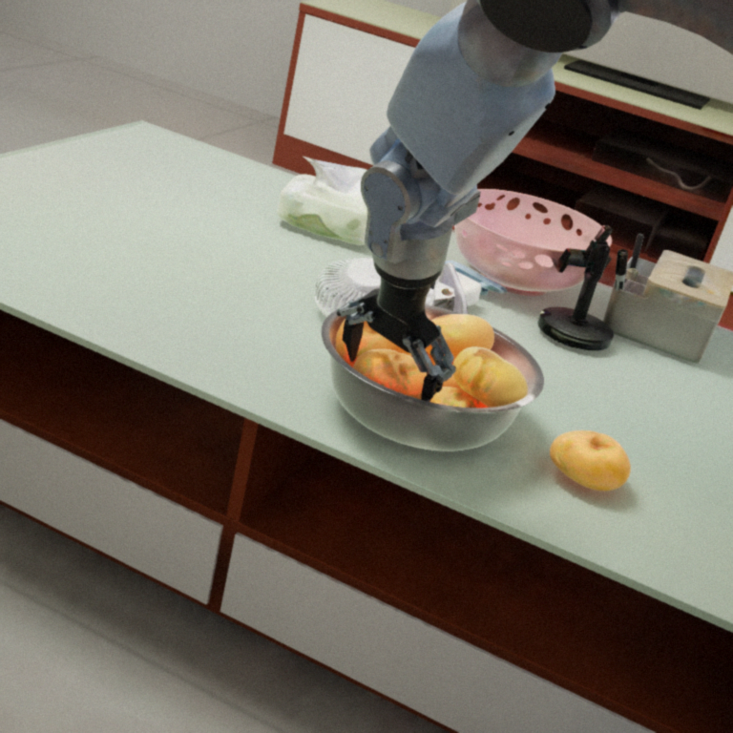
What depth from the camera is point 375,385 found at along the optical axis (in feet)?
3.632

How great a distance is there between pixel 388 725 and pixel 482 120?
87.1cm

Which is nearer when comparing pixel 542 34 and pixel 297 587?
pixel 542 34

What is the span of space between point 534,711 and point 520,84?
0.776 m

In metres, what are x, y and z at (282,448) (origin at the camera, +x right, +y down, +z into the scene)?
(-0.108, 0.106, 1.340)

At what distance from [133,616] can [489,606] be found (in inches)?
19.35

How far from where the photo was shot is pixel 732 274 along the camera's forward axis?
165.7cm

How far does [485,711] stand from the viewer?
48.39 inches

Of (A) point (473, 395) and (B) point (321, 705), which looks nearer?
(A) point (473, 395)

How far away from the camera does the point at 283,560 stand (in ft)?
4.190

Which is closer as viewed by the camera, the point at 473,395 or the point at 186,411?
the point at 473,395

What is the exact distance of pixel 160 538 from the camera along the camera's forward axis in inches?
53.19

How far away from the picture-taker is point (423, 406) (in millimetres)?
1108

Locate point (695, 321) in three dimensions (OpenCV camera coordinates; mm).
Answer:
(489, -67, 1538)

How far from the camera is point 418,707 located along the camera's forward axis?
127.0 cm

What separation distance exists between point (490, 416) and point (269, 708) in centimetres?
49.3

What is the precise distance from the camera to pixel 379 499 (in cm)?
140.6
